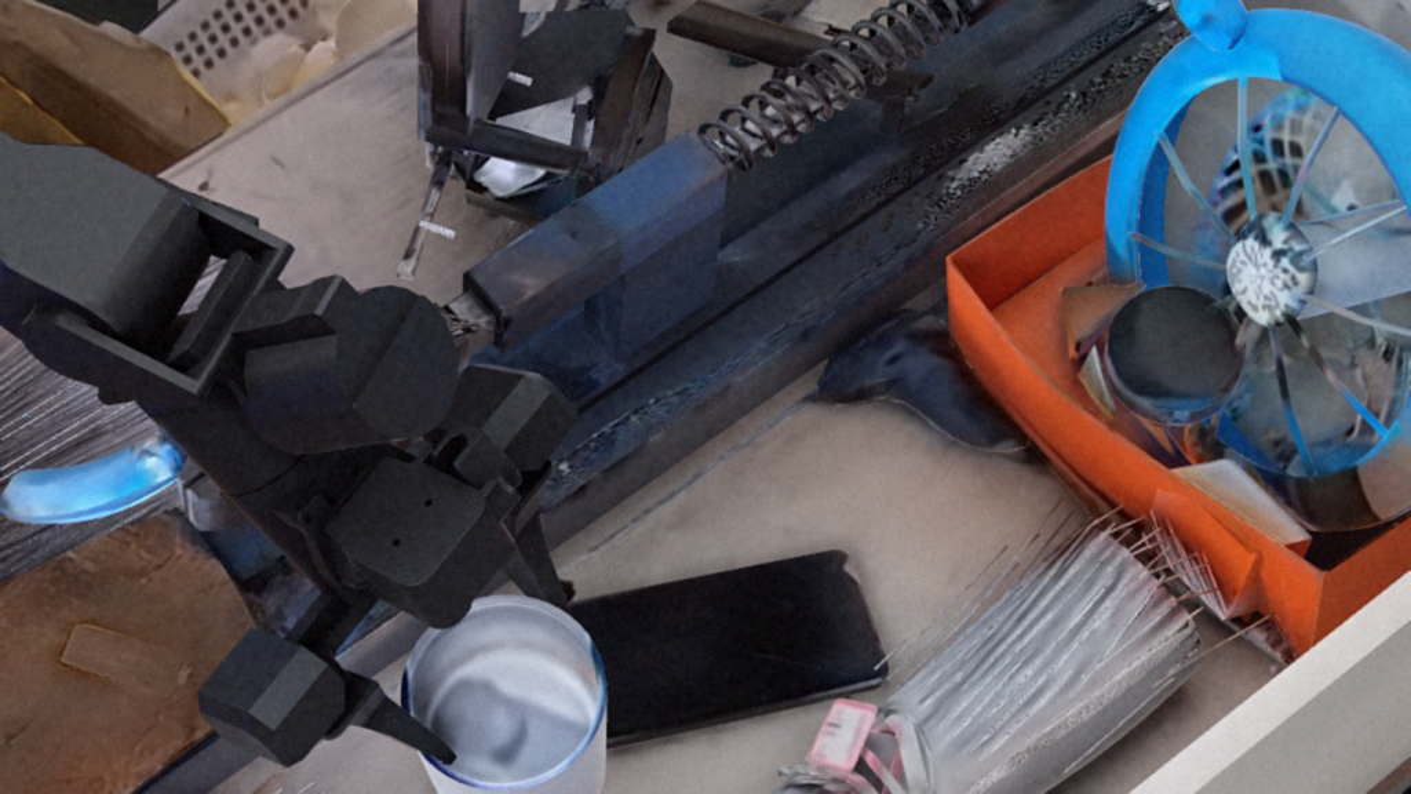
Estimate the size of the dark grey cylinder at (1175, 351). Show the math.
Real size ≈ 6.7 cm
Opposite edges: (1152, 421), (1196, 288)
Size in pixels = √((1196 - 1152)² + (421 - 288)²) = 140 px
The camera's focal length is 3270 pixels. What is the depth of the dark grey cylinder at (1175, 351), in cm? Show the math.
Depth = focal length · real size / size in pixels = 3270 · 6.7 / 140 = 156.5 cm
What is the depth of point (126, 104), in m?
1.841
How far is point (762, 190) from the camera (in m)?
1.618
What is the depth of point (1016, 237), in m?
1.611
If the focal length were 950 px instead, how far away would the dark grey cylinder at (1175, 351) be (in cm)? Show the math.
Depth = focal length · real size / size in pixels = 950 · 6.7 / 140 = 45.5 cm
